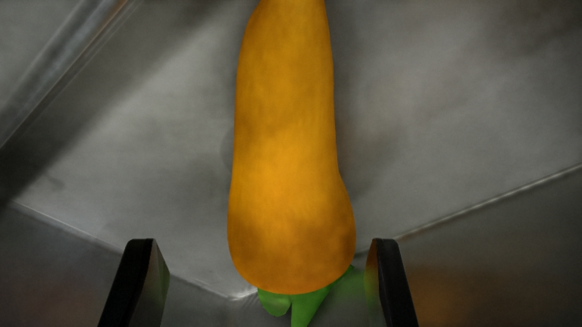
In this image, how far are the gripper's fingertips from the surface at column 416, row 59? Answer in centimetres.
6.8 cm.

How far laterally do the gripper fingers have to travel to be aligned with the surface at column 74, row 79? Answer in centimetres.
Left by 5.7 cm.

The surface at column 3, row 193 is on the left or the right of the end effector?
Left.

tcp to the surface at column 74, row 79 along the approach axis, how far
Answer in centimetres.
3.2 cm.

How far is the surface at column 3, row 193 in front of your fingers, counting only the direction they point? Answer in centimetres.
3.8 cm.

